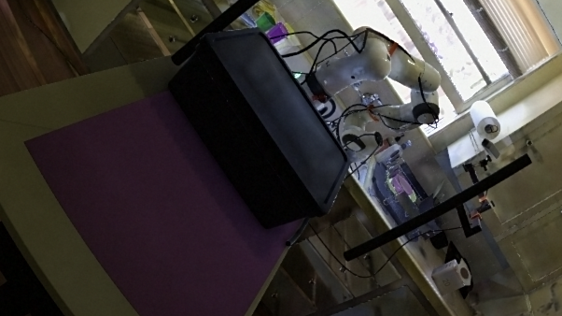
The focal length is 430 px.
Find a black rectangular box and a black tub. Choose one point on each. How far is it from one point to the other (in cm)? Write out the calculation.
Black rectangular box: at (300, 156), depth ≈ 103.8 cm
Black tub: at (196, 91), depth ≈ 99.8 cm
Difference in the image plane ≈ 29.5 cm
Depth difference = 103.8 - 99.8 = 4.0 cm
Total distance = √(difference in the image plane² + depth difference²) = √(29.5² + 4.0²) = 29.8 cm
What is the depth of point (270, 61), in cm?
122.3
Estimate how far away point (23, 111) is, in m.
0.619
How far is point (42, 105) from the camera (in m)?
0.663
